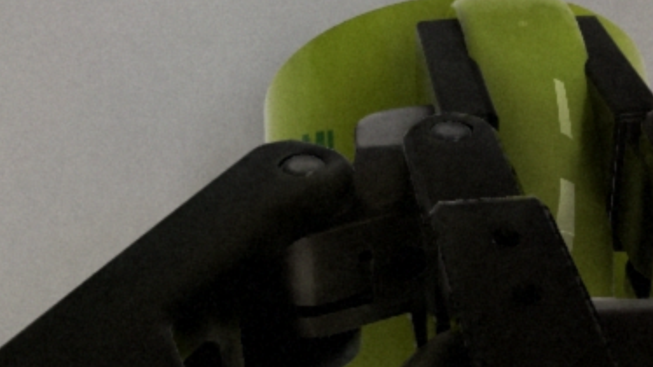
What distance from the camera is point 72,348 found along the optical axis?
9.4cm

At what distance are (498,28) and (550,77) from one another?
11mm

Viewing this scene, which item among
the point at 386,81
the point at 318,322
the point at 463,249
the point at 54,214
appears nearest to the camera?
the point at 463,249

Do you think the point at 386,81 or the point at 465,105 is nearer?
the point at 465,105

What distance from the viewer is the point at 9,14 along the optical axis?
0.298 m

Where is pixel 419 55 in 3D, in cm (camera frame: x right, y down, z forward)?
(1.4, -2.0, 16.1)

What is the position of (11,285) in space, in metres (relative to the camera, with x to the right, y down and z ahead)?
(-0.087, 0.028, 0.289)

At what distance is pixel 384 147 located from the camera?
135 mm

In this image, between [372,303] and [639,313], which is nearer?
[639,313]

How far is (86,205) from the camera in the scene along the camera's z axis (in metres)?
0.291

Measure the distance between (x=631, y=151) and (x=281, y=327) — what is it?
50mm

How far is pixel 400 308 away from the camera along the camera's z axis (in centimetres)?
12.8

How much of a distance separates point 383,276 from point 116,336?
4.0 centimetres

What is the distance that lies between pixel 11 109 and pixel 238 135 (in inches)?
2.55

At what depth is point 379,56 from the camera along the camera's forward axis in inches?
7.68

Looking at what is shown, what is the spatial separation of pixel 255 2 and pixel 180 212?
0.634 ft

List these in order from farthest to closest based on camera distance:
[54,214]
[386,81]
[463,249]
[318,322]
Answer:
[54,214] > [386,81] > [318,322] > [463,249]

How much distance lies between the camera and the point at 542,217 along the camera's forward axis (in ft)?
0.329

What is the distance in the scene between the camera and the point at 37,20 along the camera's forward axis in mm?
297

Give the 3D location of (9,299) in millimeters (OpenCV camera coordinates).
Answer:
(-87, 32, 288)

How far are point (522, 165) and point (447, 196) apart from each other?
3.2cm

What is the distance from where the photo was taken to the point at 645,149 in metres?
0.126
